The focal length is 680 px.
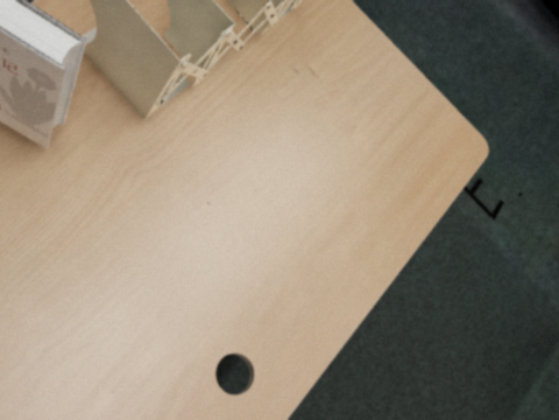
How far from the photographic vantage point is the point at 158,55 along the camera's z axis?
750mm

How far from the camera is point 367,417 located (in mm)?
1529

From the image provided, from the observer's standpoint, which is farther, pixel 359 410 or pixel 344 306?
pixel 359 410

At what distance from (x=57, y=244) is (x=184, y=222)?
15.9cm

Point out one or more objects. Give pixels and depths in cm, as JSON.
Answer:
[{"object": "expandable metal book stand", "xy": [114, 51], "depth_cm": 81.4}, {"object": "white hardcover book", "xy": [30, 50], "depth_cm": 60.5}]

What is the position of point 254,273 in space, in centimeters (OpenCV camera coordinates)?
(-3.2, 8.2, 88.1)

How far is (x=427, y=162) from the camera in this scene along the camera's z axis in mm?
1036

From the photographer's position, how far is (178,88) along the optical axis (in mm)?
909

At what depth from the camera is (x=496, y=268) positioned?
1775 millimetres

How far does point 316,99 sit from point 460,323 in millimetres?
910

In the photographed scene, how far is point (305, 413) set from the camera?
1.477 m

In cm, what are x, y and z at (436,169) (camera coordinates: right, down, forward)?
(23.5, -6.0, 103.8)

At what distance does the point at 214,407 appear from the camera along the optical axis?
81.6cm

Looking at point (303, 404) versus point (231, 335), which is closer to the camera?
point (231, 335)

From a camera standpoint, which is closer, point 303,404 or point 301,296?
point 301,296

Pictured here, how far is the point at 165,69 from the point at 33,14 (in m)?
0.175

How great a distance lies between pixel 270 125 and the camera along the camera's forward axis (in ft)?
3.117

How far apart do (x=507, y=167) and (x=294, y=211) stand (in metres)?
1.131
